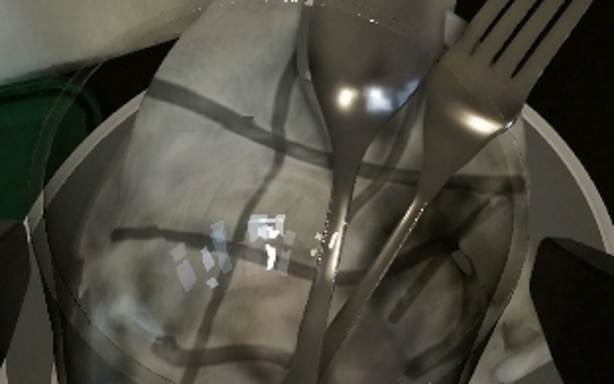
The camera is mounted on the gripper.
Q1. Calculate the distance from the wine glass at pixel (245, 184) to the fork at pixel (512, 97). Use inches.
A1. 3 inches

Q2. The wine glass at pixel (245, 184) — depth?
A: 7 inches B: 15 inches
A2. A

Q3. what is distance of the fork at pixel (512, 97) to the camera
A: 6 inches B: 13 inches
A3. A

Q4. Checking: how far is point (536, 264) from my camera right now?
A: 5 inches B: 18 inches C: 9 inches
A4. A

Q5. If I'm looking through this camera, how far away is point (420, 8)?
A: 1 inch B: 7 inches C: 3 inches D: 14 inches
A5. B

Q6. what is distance of point (585, 369) to the camera
A: 9 inches B: 6 inches C: 13 inches D: 4 inches
A6. D

Q7. Please tell me the depth of point (573, 140) as seen from the camera.
A: 18 inches B: 12 inches
A7. B

